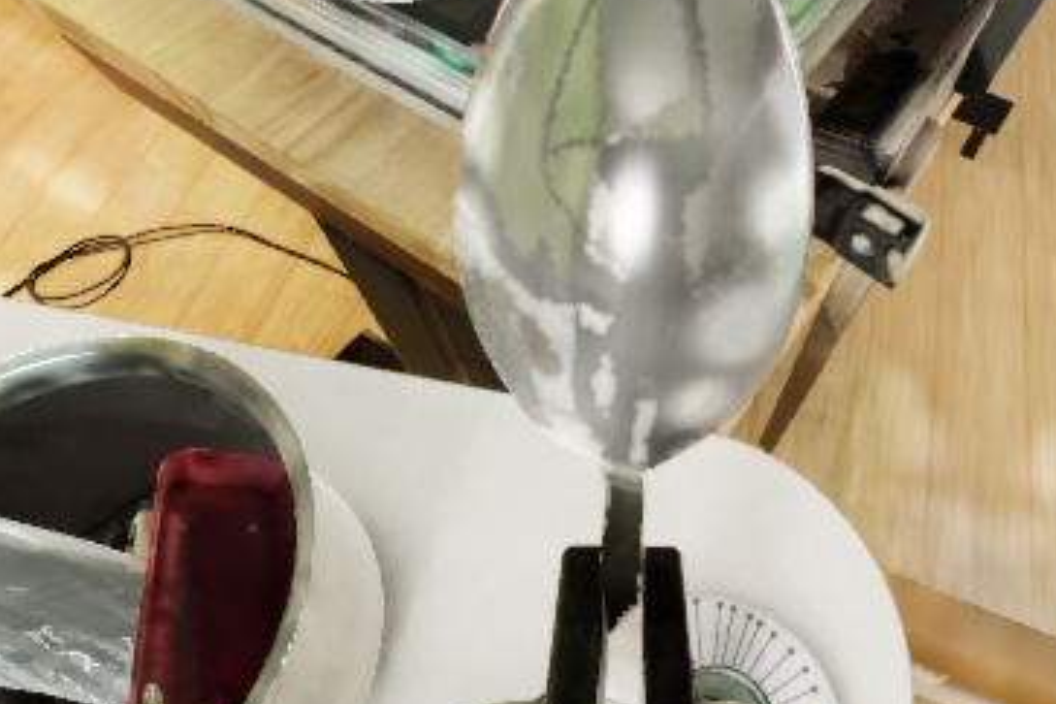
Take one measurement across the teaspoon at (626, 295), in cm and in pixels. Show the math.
Actual size ≈ 3.1 cm
Endpoints: (463, 295), (802, 295)
Size in pixels = 802 - 463 = 339 px
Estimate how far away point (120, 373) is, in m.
0.270
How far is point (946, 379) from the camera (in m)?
1.179
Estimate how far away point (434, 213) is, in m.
0.404
